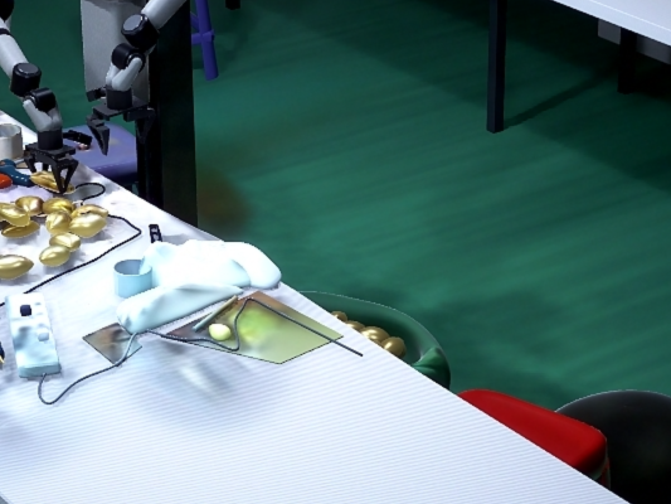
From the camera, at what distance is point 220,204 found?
260.34 inches

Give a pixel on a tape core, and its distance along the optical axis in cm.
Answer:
(131, 286), 440.2 cm

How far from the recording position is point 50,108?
188.63 inches

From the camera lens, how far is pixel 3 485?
3763 mm

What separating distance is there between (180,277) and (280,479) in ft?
2.535

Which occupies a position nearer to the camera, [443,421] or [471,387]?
[443,421]

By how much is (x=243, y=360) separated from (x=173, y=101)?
1177 mm

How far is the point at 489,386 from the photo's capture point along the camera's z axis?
557.3cm

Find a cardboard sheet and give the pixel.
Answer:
(280, 347)

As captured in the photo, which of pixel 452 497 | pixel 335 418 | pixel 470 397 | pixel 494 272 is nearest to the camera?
pixel 452 497

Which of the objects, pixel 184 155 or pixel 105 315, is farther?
pixel 184 155

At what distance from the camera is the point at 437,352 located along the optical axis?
16.382 feet

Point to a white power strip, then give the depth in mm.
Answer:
[35,332], 4226 mm

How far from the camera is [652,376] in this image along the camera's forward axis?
5.617 meters

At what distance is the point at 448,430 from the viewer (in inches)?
154.69

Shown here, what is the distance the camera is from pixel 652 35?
233.25 inches

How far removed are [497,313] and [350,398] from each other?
6.421ft

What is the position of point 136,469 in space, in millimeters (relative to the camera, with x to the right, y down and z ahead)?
(-349, 381, 3811)

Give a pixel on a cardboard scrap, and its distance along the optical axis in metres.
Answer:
(115, 333), 4.272 metres

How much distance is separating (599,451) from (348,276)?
1.863 m

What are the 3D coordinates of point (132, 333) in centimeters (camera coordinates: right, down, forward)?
(-39.8, 15.9, 426.5)
